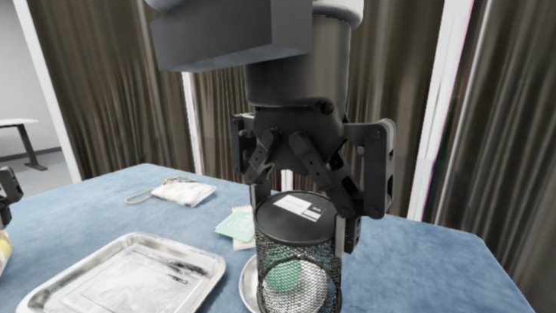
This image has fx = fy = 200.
the notebook at (252,243) to the green packet at (244,224) straight line ... 2.1 inches.
farther target (the green packet at (244,224), the surface at (353,311)) ... The green packet at (244,224).
distance camera to the white snack bag at (173,191) ... 23.6 inches.
camera range to the mesh holder at (285,216) ... 7.2 inches.
the notebook at (252,243) camera range ... 16.0 inches.
extra camera distance the surface at (151,200) compared to the surface at (51,312) ... 12.0 inches.
